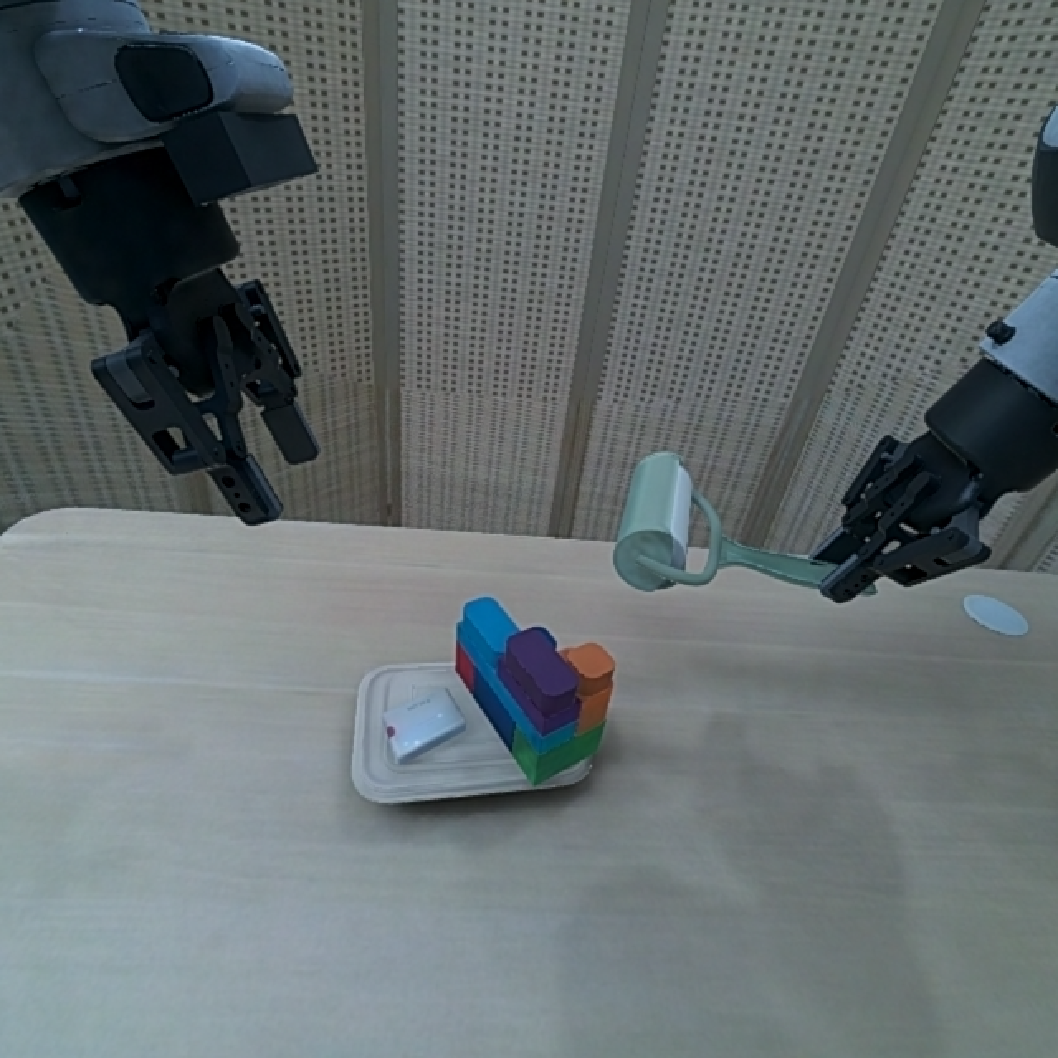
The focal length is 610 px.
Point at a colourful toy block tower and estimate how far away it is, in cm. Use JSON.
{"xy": [539, 726], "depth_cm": 41.1}
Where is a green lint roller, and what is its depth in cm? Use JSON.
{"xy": [662, 552], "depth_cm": 40.7}
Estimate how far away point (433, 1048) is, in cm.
36.2
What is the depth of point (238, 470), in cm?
30.5
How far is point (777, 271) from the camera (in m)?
1.235
